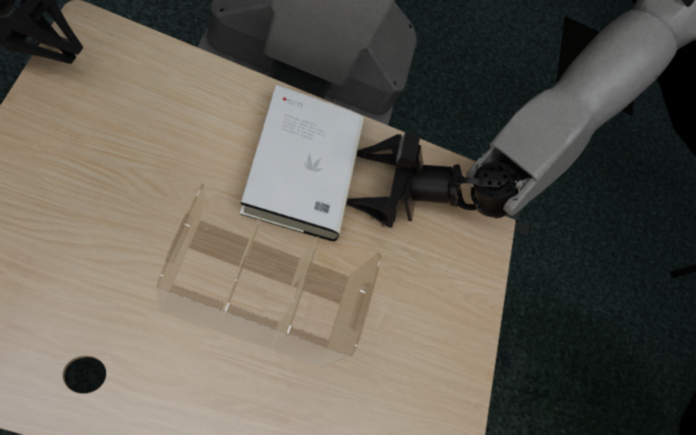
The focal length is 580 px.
Q1. How far away does point (588,228) sit from the point where this was shot, in centimetres?
A1. 185.9

Q2. is point (686,218) more distant from the lens than the hardcover book at (290,185)
A2. yes

Q3. Please tell me whether point (384,186) or the transparent book stand at (353,298) is farther from the camera.
A3. point (384,186)

